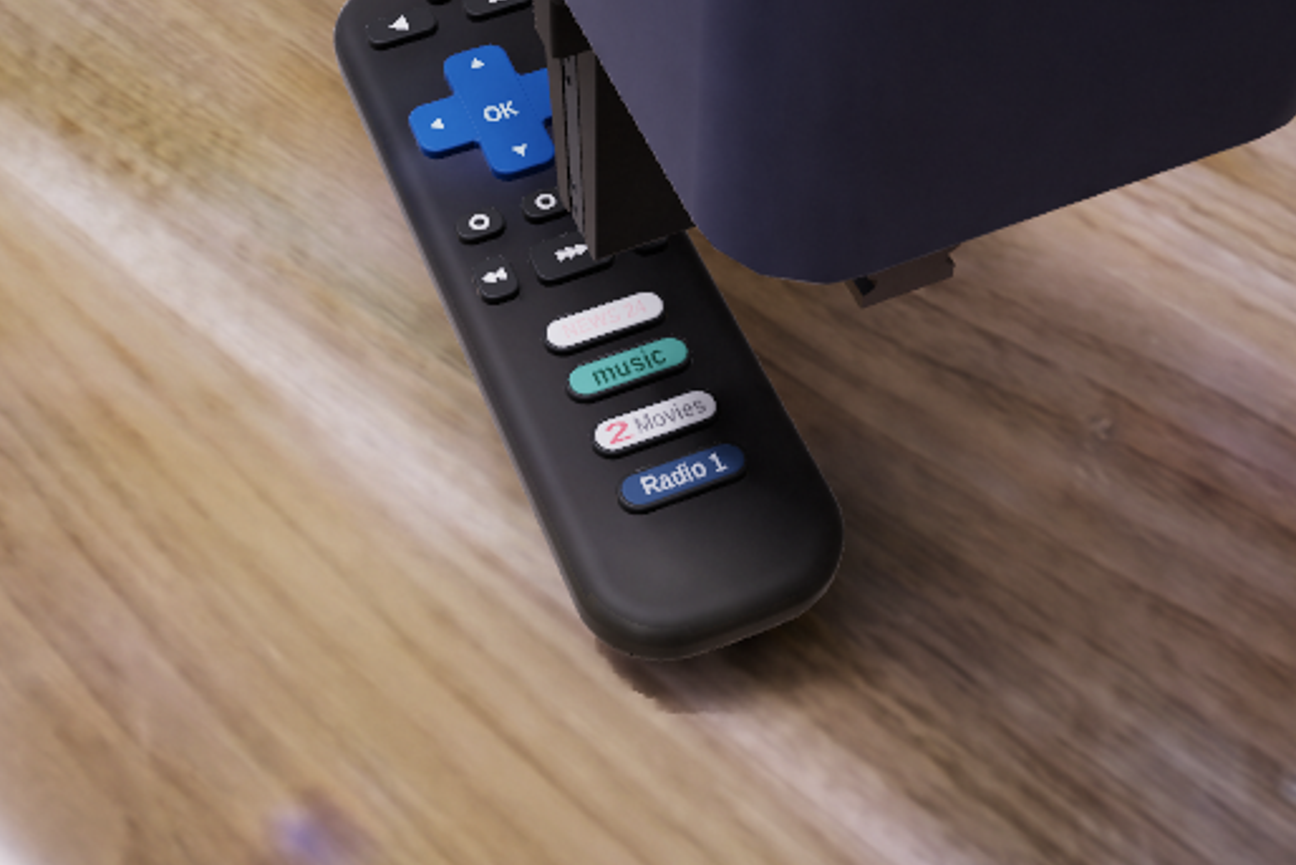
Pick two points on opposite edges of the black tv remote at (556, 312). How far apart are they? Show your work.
True size ≈ 4.0 cm
Edges: (464, 353), (697, 250)
Apparent size = √((697 - 464)² + (353 - 250)²) = 255 px
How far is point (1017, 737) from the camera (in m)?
0.228
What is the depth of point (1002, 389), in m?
0.259
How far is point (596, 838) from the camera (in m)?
0.222
